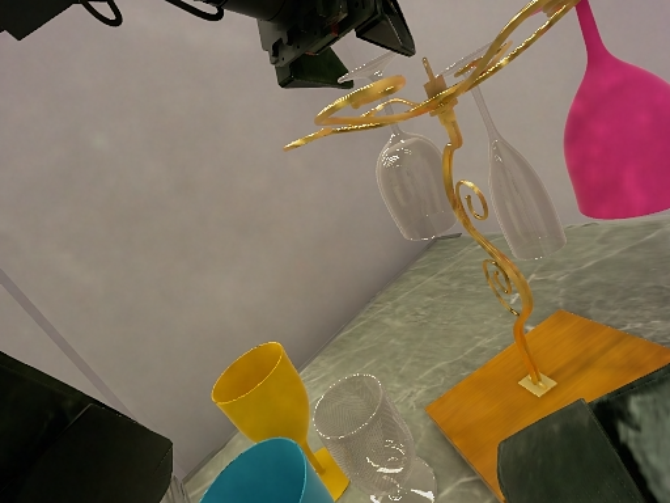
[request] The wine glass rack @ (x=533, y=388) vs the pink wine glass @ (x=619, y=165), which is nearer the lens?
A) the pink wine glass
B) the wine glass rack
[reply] A) the pink wine glass
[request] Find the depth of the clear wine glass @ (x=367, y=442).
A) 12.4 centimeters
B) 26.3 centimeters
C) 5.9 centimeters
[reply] B) 26.3 centimeters
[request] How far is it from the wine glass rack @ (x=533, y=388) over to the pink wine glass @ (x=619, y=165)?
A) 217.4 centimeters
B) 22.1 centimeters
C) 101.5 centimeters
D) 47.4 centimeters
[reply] B) 22.1 centimeters
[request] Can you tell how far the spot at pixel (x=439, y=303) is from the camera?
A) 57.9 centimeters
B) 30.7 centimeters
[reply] A) 57.9 centimeters
